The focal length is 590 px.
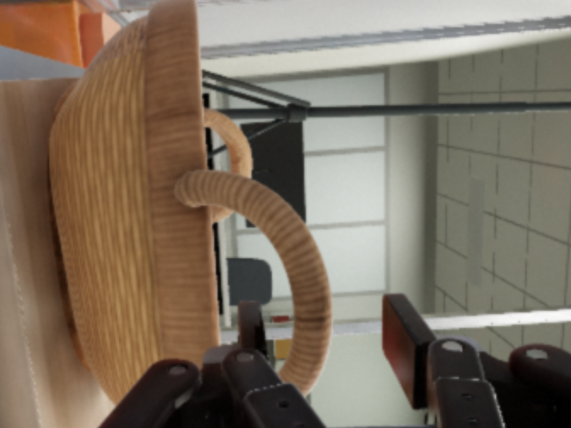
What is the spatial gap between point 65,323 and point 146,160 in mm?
112

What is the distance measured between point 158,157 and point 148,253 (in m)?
0.040

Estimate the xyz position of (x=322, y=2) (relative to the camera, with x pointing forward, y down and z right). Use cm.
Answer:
(168.0, -57.4, 9.0)

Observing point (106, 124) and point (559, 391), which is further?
point (106, 124)

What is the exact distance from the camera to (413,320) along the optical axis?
7.39 inches

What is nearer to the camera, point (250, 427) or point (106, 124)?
point (250, 427)

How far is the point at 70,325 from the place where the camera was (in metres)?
0.290

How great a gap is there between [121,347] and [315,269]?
4.05 inches

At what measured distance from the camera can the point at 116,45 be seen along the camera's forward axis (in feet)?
0.926

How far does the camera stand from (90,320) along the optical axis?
262 millimetres

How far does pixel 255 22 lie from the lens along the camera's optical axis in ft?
6.511

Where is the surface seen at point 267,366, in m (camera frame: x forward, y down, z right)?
(0.155, 0.040, -0.005)

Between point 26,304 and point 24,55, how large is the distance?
167 mm

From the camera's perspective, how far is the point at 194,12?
0.271 metres

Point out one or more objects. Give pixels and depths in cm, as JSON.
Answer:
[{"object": "brown wicker basket", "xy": [119, 291], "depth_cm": 24.6}, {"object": "light stand", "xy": [291, 112], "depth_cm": 125.1}]

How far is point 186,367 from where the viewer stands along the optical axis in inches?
6.26

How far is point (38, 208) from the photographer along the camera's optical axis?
259 mm
